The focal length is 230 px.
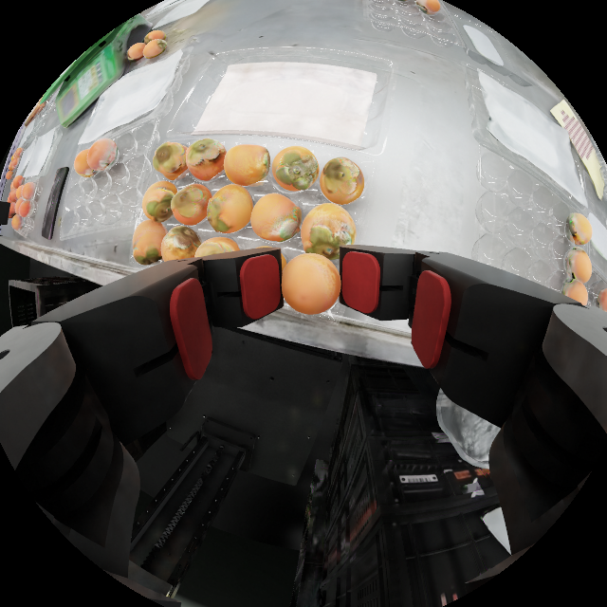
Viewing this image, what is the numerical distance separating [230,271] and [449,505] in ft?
1.467

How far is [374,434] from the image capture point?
1.406 feet

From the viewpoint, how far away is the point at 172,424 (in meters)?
0.655

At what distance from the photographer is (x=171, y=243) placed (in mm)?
174

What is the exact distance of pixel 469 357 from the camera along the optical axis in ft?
0.180

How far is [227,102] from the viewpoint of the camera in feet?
0.624

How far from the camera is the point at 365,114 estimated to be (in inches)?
6.98

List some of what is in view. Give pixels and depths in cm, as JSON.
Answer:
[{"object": "white sheet", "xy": [139, 104], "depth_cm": 19.2}, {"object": "orange persimmon", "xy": [313, 278], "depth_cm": 13.2}]

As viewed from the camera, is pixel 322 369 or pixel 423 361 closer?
pixel 423 361

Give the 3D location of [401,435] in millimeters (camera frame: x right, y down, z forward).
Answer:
(218, 294, 420)

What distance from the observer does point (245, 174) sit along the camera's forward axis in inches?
6.59

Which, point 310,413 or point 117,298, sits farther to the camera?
point 310,413

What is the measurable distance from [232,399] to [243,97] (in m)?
0.679

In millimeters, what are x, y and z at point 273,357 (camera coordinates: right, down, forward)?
(-76, 136, 568)

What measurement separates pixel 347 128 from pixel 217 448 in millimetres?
797

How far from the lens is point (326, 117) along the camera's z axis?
7.19 inches

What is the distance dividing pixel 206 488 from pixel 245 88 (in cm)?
79.6

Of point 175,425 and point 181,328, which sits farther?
point 175,425
